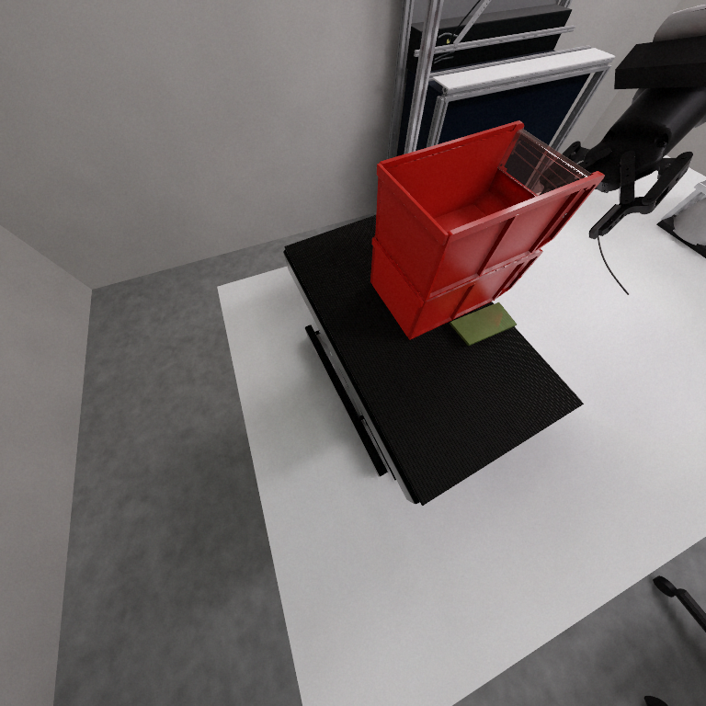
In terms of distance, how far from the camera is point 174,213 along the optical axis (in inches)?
58.47

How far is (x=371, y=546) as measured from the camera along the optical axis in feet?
1.445

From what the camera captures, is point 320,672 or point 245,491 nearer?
point 320,672

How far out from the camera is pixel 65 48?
0.913 meters

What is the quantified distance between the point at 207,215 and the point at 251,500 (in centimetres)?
168.1

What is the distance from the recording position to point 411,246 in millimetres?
225

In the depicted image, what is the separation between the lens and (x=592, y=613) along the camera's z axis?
936mm

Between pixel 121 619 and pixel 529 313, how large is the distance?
1794 mm

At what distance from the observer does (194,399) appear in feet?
4.341

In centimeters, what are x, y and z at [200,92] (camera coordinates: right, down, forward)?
(-70.2, -120.2, 112.7)

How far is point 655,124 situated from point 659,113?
0.035 ft

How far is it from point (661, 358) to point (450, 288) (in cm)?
75.4

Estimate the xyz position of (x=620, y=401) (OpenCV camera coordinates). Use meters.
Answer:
(0.607, 0.110, 0.555)

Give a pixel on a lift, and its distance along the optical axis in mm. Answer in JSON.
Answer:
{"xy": [467, 396], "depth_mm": 285}

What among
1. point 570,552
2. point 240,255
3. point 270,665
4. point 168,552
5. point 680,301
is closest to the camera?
point 570,552

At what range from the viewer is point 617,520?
1.493 ft

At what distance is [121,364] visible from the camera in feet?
4.656

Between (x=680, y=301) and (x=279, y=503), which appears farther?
(x=680, y=301)

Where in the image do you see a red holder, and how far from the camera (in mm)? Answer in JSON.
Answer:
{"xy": [402, 308], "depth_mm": 294}

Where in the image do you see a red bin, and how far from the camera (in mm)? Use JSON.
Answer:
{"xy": [461, 231], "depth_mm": 175}
